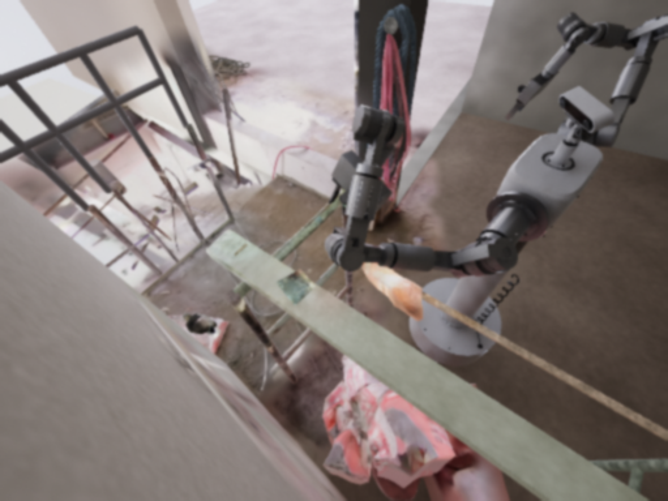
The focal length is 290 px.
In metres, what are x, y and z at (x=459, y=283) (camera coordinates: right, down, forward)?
(0.656, 0.173, 1.526)

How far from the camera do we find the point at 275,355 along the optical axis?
55.82 inches

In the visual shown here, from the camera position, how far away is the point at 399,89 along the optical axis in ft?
5.295

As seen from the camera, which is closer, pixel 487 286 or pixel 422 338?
pixel 487 286

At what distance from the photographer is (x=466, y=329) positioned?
1.739 meters

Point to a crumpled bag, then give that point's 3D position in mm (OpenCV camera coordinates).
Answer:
[346,445], at (51, 795, 1195)

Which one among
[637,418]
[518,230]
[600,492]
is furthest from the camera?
[637,418]

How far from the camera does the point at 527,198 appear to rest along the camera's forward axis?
0.842m

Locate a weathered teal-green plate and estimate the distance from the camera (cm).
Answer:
(300, 283), 89.4 cm

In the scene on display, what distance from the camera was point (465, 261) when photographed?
31.69 inches

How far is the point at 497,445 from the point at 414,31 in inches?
66.16

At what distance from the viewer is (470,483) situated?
3.789ft

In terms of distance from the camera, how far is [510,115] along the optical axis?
4.179 feet

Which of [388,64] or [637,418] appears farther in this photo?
[388,64]

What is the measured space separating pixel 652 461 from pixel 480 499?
704 mm

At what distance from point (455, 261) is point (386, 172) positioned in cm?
117.2

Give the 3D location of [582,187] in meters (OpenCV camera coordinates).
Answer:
(0.710, -0.181, 0.836)

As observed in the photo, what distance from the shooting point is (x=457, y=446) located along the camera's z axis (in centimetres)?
126.1

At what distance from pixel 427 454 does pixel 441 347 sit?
75.4 cm

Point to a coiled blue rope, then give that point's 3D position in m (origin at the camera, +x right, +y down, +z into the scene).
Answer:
(381, 28), at (0.228, -1.067, 1.405)

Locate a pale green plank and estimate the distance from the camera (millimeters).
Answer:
(425,377), 716 millimeters

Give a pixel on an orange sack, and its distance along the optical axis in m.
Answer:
(392, 286), 1.378 m
